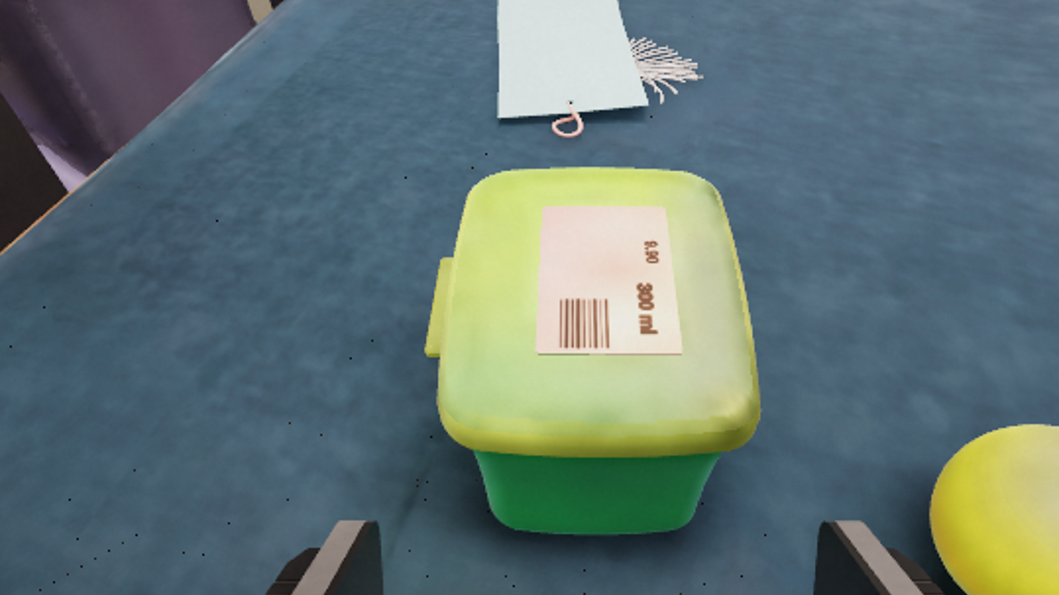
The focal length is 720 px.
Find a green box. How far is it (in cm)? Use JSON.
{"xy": [568, 421], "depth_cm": 14.9}
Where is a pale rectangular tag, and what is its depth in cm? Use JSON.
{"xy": [557, 38], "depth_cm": 38.1}
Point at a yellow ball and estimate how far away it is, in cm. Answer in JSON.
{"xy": [1048, 548], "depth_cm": 15.7}
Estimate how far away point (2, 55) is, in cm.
44.5
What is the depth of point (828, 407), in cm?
23.2
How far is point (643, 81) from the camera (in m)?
0.36
